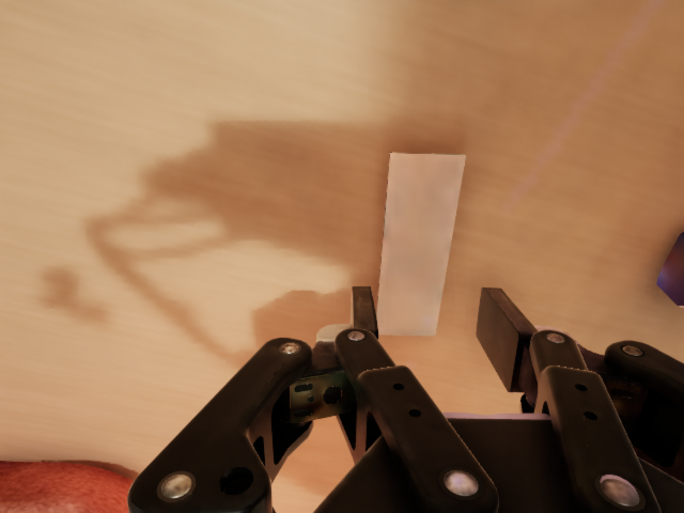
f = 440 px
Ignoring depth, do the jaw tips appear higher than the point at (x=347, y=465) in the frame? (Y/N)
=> Y.
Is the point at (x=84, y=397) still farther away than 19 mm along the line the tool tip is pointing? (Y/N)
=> Y.
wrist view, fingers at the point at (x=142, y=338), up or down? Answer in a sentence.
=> The gripper should go down.
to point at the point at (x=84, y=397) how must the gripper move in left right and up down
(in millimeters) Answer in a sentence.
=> Translate 162 mm left and 65 mm down.
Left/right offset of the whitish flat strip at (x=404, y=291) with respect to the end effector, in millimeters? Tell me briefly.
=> About 5 mm left, I think.
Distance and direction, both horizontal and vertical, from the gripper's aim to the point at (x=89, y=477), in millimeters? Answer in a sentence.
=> Shift it 167 mm left and 114 mm down.
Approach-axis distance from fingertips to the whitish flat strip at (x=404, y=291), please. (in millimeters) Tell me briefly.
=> About 17 mm along the axis.
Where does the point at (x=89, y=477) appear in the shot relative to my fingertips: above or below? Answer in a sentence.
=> The point at (x=89, y=477) appears below the fingertips in the shot.
